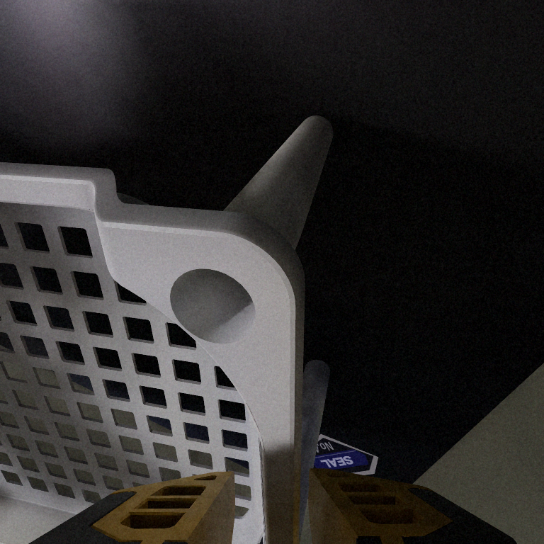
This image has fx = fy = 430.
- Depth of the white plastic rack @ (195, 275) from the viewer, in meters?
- 0.084 meters from the camera.
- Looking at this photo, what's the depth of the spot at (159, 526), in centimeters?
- Somewhere near 8.6 centimeters.
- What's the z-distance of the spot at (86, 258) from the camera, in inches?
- Depth: 4.8 inches.
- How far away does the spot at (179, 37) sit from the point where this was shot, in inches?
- Depth: 8.3 inches.
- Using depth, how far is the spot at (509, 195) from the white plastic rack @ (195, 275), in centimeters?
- Around 18.2 centimeters.
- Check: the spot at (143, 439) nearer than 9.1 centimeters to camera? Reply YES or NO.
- NO
